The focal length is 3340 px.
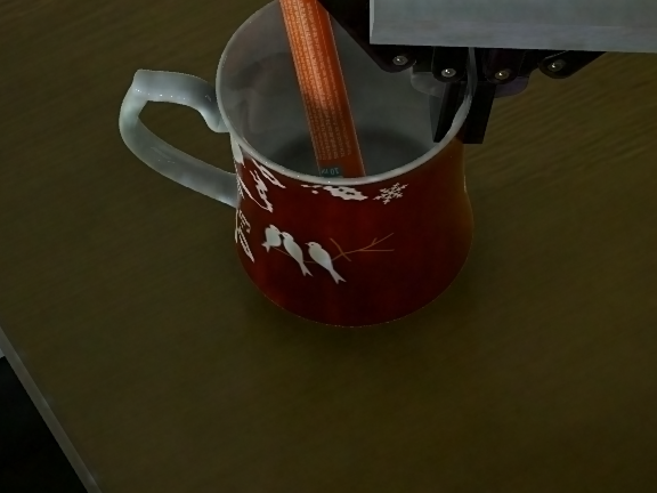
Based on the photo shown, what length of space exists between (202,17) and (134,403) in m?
0.191

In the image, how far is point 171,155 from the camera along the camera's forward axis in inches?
49.24

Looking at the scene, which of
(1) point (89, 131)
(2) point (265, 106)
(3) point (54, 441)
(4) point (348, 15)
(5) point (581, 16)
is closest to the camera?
(5) point (581, 16)

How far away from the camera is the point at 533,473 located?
1.242m

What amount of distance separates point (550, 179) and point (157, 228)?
156mm

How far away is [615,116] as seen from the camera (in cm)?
133.9

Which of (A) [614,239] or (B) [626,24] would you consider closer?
(B) [626,24]

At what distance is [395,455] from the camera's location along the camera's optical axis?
49.23 inches

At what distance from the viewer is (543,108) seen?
1.344 m

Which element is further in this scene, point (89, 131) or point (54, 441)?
point (54, 441)

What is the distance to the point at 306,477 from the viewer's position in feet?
4.091

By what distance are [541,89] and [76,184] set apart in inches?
7.52

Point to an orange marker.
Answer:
[332, 100]

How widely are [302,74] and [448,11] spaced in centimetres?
20.7

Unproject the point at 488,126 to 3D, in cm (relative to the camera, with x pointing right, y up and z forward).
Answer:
(6.4, 4.8, 134.0)

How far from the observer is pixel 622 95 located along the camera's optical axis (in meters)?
1.345

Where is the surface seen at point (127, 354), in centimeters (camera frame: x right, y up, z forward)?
(-7.7, -4.1, 128.5)

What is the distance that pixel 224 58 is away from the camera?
47.68 inches
